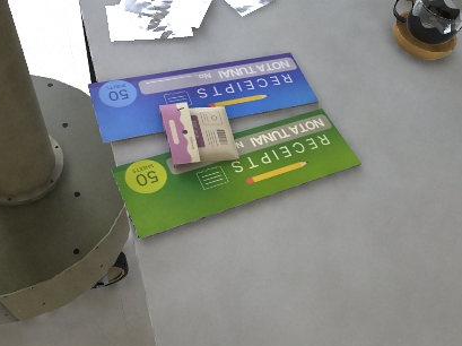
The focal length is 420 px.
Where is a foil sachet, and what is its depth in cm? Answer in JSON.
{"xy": [139, 28], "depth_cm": 58.6}
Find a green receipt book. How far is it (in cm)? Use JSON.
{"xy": [312, 158], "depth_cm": 50.7}
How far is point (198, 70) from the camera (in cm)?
55.7
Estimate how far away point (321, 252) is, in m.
0.454
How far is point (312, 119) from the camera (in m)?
0.538
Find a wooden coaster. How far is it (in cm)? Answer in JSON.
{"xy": [433, 53], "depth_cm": 60.8}
